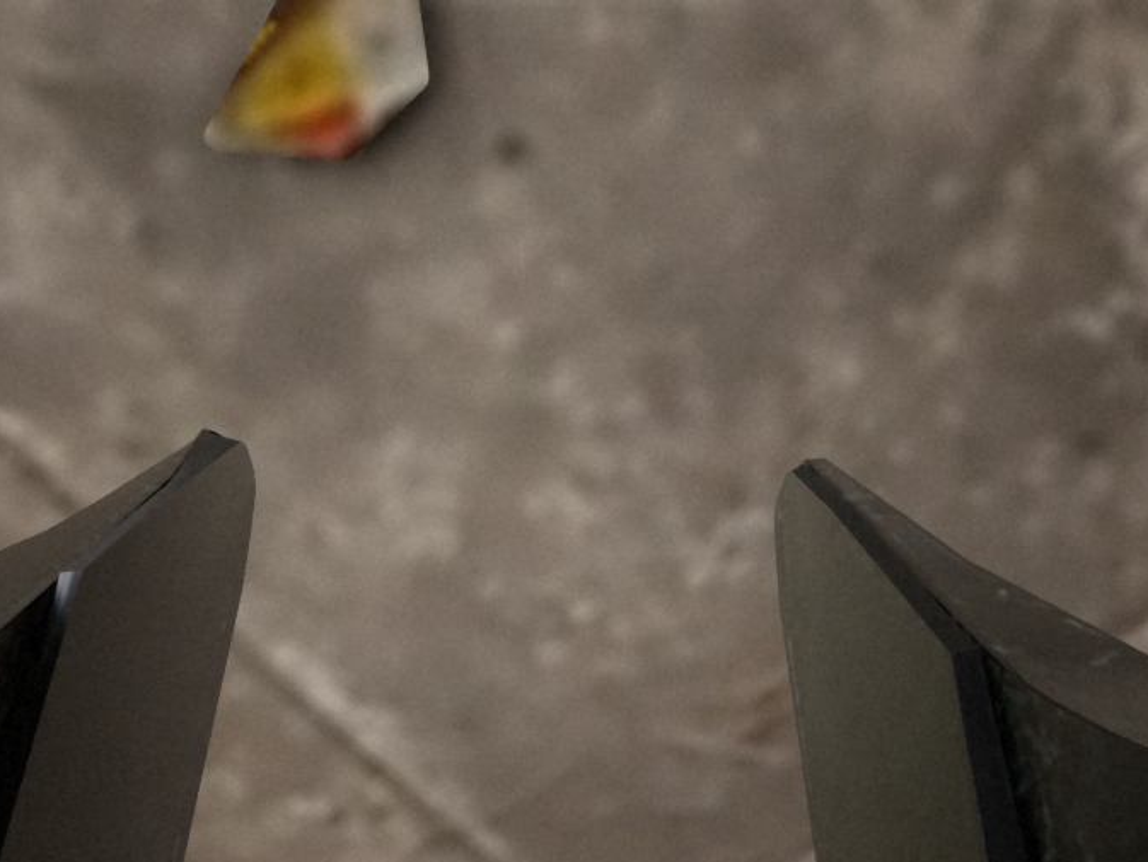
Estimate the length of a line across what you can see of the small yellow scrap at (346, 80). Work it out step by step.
Actual size ≈ 2.9 cm
Edges: (234, 80), (428, 80)
Size in the image = 428 - 234 = 194 px
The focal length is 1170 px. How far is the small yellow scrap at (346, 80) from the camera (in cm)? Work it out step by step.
Depth = focal length · actual size / size in the image = 1170 · 2.9 / 194 = 17.5 cm
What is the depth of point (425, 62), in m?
0.18
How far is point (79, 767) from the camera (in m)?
0.10
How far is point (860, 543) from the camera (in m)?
0.11
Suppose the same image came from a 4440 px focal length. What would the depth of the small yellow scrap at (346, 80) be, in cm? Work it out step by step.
Depth = focal length · actual size / size in the image = 4440 · 2.9 / 194 = 66.4 cm
